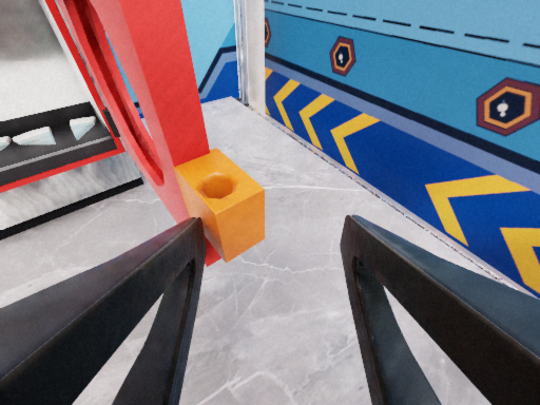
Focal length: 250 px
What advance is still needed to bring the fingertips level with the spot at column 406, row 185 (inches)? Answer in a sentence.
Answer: The fingertips would come level with the spot at column 406, row 185 after a forward move of 8.8 in.
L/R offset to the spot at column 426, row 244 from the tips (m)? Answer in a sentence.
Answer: The horizontal offset in the image from the tool tip to the spot at column 426, row 244 is 0.150 m right.
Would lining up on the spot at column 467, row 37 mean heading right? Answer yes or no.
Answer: yes
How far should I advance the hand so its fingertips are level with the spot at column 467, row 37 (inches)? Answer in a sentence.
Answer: The gripper's remaining advance to be level with the spot at column 467, row 37 is 7.8 in.
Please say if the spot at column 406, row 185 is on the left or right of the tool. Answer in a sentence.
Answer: Measured against the claw, the spot at column 406, row 185 lies right.
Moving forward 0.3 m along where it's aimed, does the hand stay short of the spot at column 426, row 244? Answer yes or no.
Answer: no
